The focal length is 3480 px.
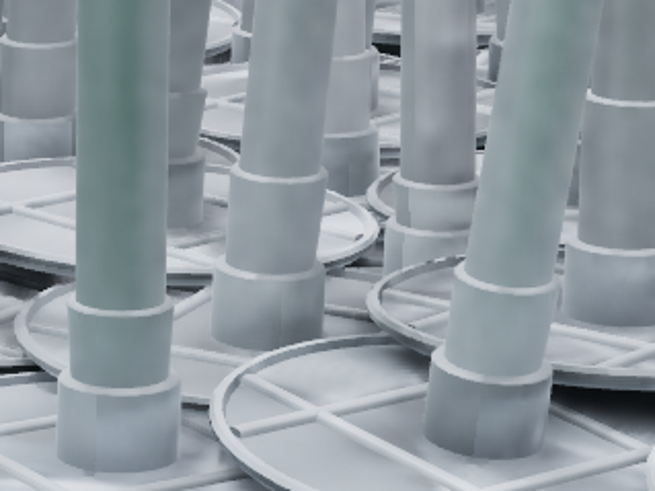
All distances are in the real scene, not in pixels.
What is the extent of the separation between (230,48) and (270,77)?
0.317 metres

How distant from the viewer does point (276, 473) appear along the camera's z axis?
582mm

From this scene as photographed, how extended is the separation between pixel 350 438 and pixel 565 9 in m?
0.084

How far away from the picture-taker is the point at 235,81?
0.892m

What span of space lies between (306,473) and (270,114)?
0.092 metres

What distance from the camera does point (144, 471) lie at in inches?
23.60

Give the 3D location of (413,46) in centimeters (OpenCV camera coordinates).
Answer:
(1.8, -4.1, 71.1)

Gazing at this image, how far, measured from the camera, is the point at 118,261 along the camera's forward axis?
59.2cm

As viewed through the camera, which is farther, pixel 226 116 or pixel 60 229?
pixel 226 116

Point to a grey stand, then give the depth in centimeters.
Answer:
(463,444), 60.3 centimeters

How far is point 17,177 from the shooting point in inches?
30.07

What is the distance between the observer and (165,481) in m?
0.590

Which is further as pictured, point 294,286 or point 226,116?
point 226,116

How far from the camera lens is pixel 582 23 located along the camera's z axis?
0.586m

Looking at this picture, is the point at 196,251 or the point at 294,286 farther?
the point at 196,251

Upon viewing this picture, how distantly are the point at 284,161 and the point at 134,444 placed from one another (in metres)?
0.081

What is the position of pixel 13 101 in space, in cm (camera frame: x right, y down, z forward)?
(-7.1, -3.2, 78.3)

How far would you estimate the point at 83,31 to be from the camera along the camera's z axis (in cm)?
58.6
